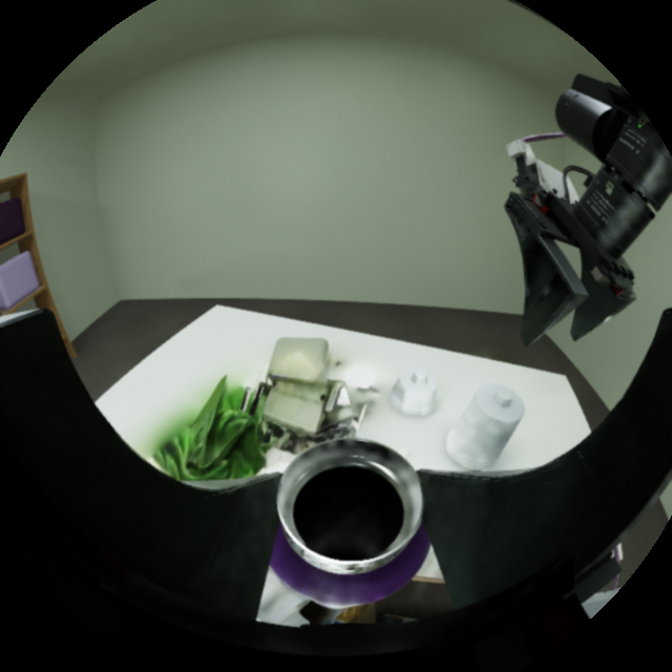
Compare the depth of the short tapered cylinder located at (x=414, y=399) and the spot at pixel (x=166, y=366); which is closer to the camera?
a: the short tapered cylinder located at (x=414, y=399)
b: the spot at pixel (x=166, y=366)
a

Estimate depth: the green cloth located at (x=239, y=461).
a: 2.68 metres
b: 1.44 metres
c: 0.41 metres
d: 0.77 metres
c

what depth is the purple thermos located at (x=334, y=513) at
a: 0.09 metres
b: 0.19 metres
b

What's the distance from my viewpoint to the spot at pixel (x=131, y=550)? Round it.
0.02 metres

